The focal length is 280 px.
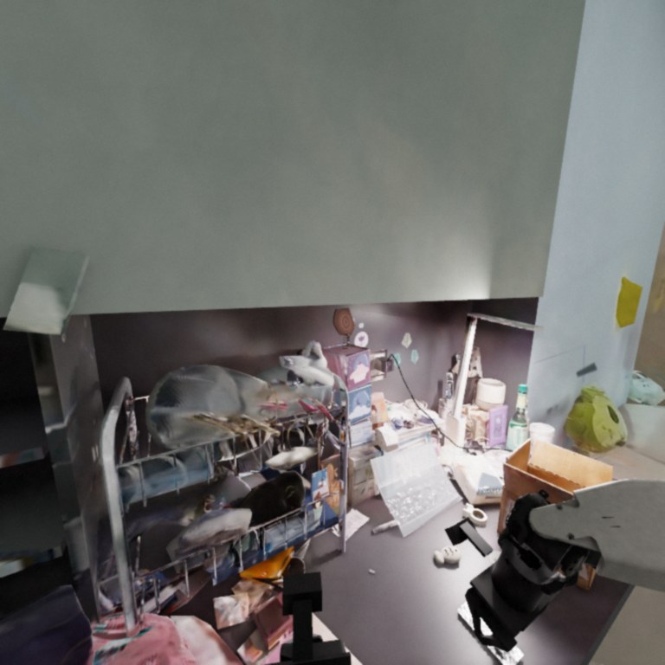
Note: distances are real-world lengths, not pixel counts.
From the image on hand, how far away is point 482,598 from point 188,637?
433 mm

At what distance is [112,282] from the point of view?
0.347 m

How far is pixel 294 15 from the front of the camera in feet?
1.324

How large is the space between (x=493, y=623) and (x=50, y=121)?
2.655 feet

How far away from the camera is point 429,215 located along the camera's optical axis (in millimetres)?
600

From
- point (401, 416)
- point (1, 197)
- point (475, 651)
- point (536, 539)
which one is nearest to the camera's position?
point (1, 197)

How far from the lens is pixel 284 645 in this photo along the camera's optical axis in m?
0.317

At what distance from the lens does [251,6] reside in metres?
0.375

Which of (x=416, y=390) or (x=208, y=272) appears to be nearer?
(x=208, y=272)

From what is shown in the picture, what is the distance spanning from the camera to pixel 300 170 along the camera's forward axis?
444mm

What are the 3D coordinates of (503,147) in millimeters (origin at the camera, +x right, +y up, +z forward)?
(415, 449, 688)

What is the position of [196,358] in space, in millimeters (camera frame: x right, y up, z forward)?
(-303, -59, 634)

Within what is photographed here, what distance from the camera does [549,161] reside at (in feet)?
2.631

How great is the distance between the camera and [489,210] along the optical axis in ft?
2.296

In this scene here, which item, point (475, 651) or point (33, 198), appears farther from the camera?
point (475, 651)

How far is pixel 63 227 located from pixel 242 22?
1.139 ft
